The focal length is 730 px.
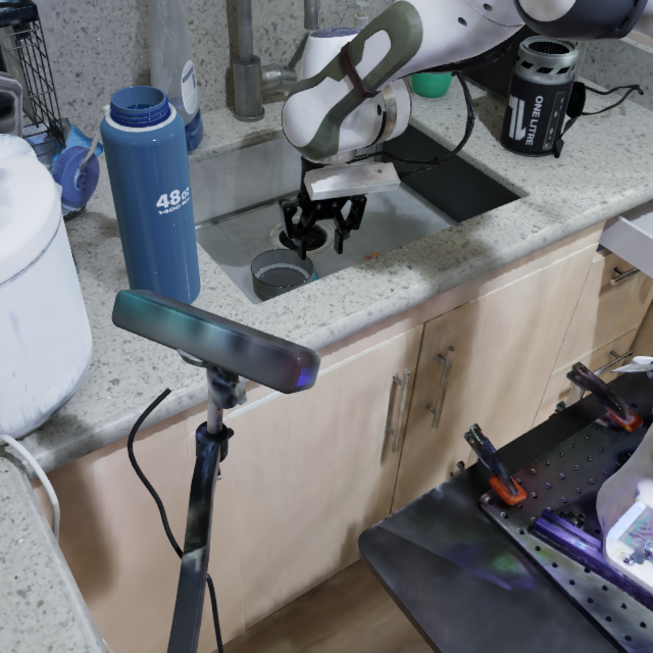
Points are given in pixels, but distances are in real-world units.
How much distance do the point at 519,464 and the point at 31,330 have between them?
61.1cm

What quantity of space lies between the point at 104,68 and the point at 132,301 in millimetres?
785

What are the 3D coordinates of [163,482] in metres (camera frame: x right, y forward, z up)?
(-0.219, 0.981, -0.209)

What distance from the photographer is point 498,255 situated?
108.4 centimetres

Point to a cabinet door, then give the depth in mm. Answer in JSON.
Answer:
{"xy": [315, 458], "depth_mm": 1181}

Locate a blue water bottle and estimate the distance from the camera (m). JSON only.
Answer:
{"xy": [166, 227], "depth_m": 0.860}

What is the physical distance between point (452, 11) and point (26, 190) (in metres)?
0.463

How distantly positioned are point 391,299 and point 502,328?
36.7 centimetres

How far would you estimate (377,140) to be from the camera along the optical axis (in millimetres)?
959

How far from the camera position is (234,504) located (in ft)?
3.669

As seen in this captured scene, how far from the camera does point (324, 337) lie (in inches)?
37.37

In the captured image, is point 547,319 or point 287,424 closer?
point 287,424

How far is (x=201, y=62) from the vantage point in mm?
1295

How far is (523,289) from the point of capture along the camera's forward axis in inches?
49.06

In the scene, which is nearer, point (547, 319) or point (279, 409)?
point (279, 409)

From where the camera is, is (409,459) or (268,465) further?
(409,459)

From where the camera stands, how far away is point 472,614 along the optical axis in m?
0.790

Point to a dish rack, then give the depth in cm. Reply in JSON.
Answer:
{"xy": [9, 8], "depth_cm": 86.7}

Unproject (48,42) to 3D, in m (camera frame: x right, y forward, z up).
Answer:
(-0.429, 1.125, 0.438)

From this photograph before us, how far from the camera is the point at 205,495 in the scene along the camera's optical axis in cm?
55.8
